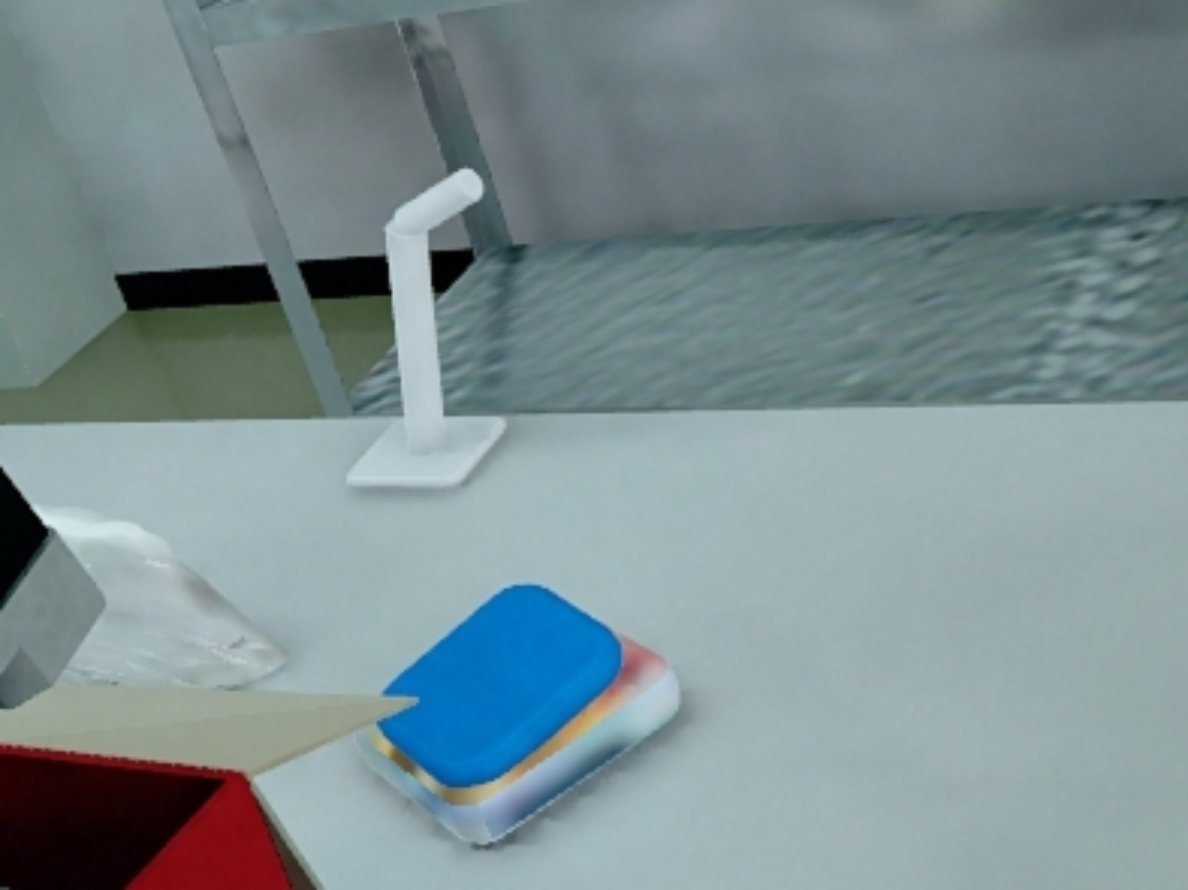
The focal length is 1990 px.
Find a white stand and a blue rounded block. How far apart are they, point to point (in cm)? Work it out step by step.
White stand: pixel (408, 441), depth ≈ 114.3 cm
Blue rounded block: pixel (471, 731), depth ≈ 83.7 cm
Gap in the image plane ≈ 13.5 cm
Depth gap = 114.3 - 83.7 = 30.6 cm
Straight-line distance = √(gap in the image plane² + depth gap²) = √(13.5² + 30.6²) = 33.4 cm
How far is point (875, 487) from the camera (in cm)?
98.6
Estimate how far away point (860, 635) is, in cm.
88.6
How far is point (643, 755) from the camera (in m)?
0.858
